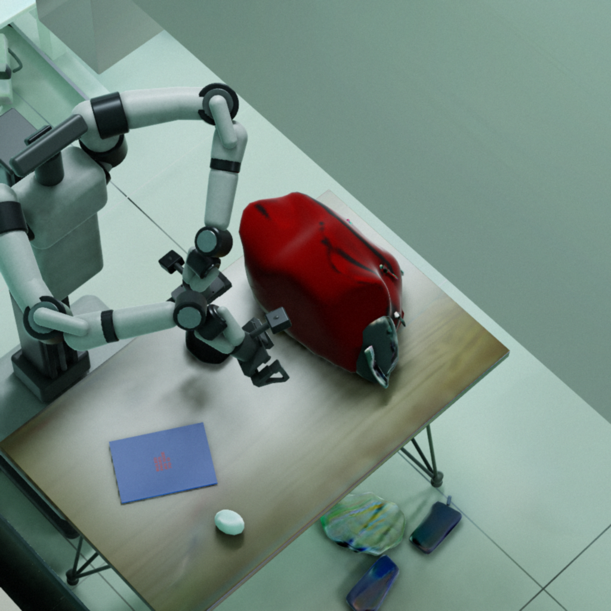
viewer distance to the red backpack at <312, 280>	3.9 meters
depth of the dark navy case at <438, 524>	4.7 meters
nearer of the surface at <25, 592> and the small white ball at <230, 522>	the small white ball at <230, 522>
